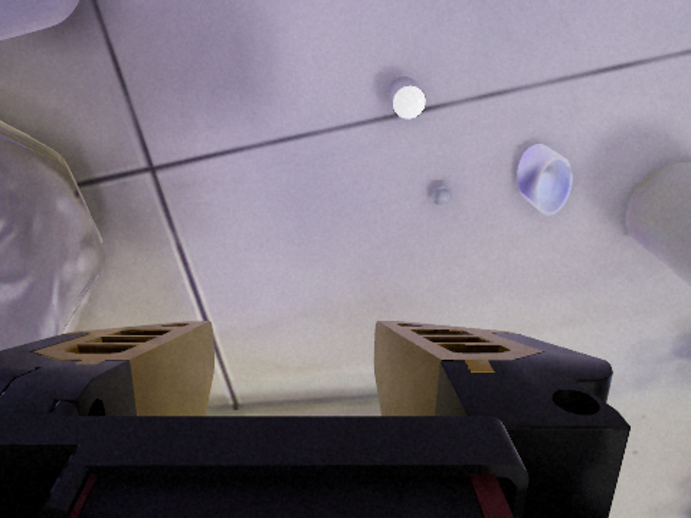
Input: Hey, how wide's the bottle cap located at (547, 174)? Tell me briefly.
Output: Looks like 31 mm.
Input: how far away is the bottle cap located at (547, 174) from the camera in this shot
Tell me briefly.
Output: About 302 mm.
